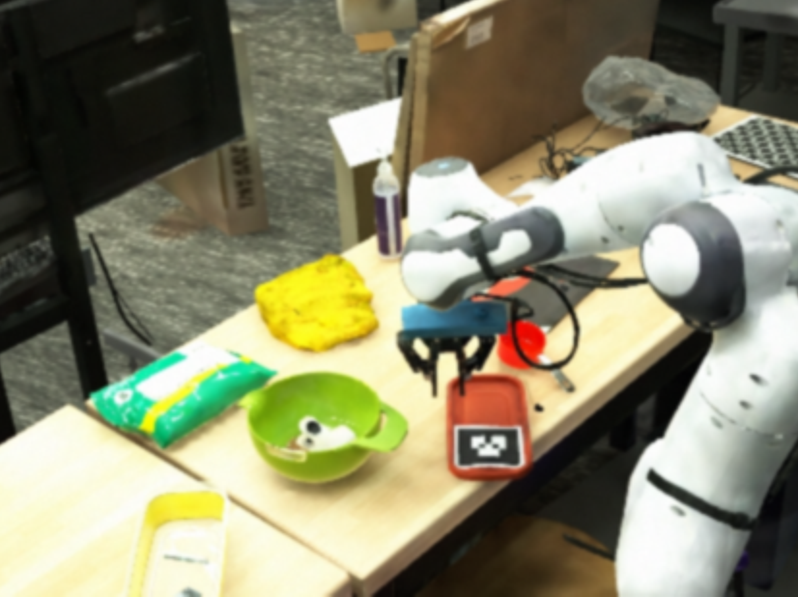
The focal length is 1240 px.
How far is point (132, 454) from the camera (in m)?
1.811
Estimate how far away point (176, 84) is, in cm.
293.7
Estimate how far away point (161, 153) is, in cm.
300.0
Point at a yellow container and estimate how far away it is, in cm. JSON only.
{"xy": [161, 528], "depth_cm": 165.2}
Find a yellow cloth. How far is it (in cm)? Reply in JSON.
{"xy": [323, 323], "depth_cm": 203.8}
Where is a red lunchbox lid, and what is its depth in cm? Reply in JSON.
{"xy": [482, 433], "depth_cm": 177.2}
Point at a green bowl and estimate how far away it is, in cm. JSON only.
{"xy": [308, 391], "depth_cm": 180.5}
